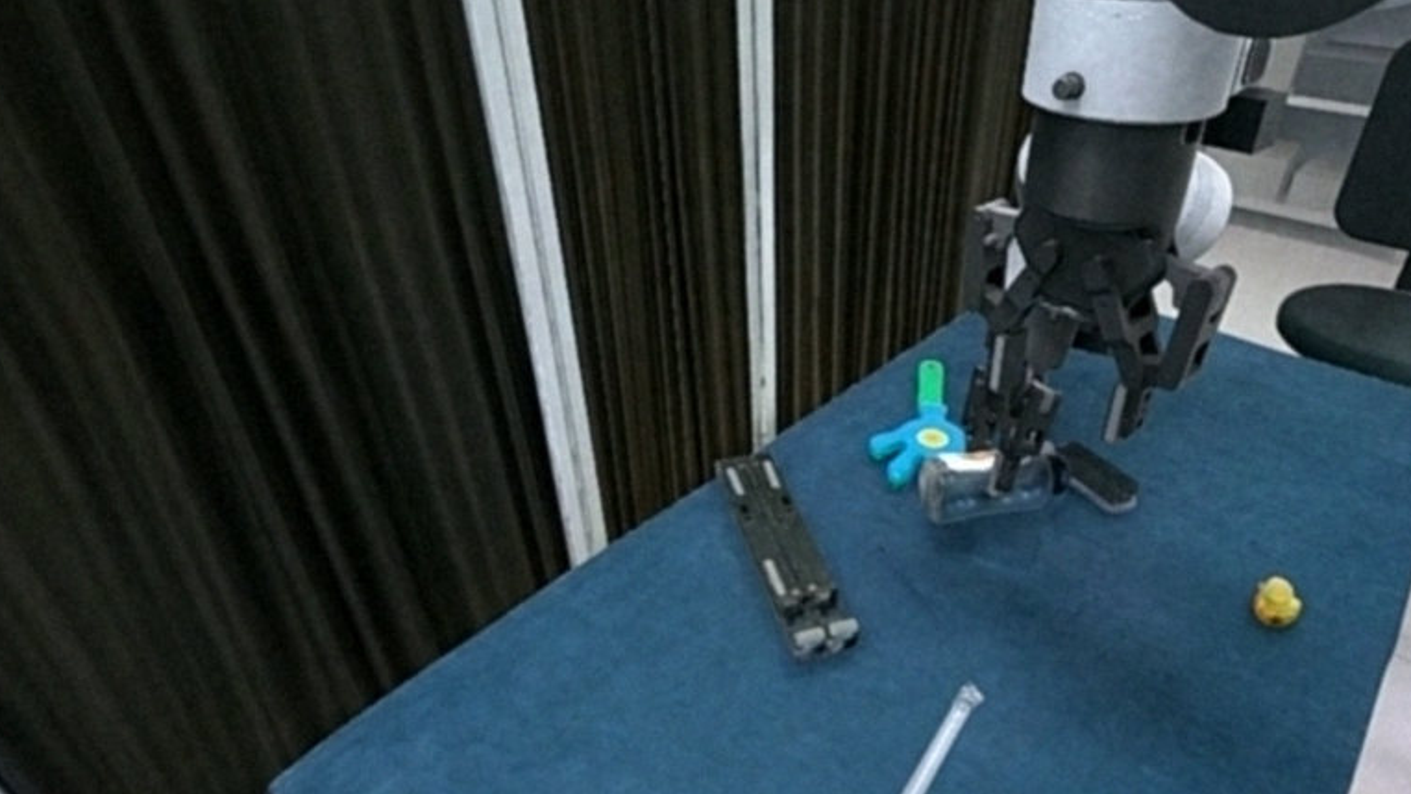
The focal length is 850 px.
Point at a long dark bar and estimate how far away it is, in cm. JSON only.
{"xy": [777, 533], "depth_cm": 80.2}
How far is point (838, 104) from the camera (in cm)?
137.8
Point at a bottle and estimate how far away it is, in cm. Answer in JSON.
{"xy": [957, 493], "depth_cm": 74.9}
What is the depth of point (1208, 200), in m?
0.63
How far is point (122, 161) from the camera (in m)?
0.56
